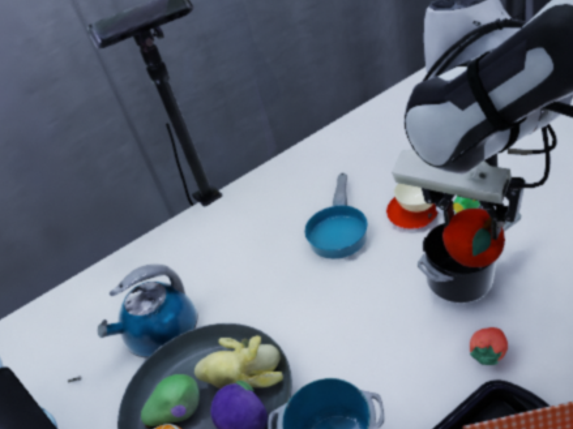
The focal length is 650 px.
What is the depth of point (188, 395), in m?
0.91
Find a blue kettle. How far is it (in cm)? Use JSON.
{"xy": [140, 327], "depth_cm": 100.0}
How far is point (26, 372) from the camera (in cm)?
103.8
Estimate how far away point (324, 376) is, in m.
0.96
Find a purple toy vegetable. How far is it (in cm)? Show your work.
Position in the image: (236, 412)
Opposite edges: (216, 427), (259, 399)
Size in pixels = sqrt((259 - 216)^2 + (427 - 399)^2) = 51 px
Actual size ≈ 6.6 cm
Depth = focal length * actual size / size in pixels = 650 * 6.6 / 51 = 84.1 cm
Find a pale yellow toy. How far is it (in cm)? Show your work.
Position in the image: (261, 357)
Opposite edges: (198, 363), (279, 361)
Size in pixels = sqrt((279 - 198)^2 + (363 - 361)^2) = 81 px
Actual size ≈ 11.6 cm
Depth = focal length * actual size / size in pixels = 650 * 11.6 / 81 = 93.1 cm
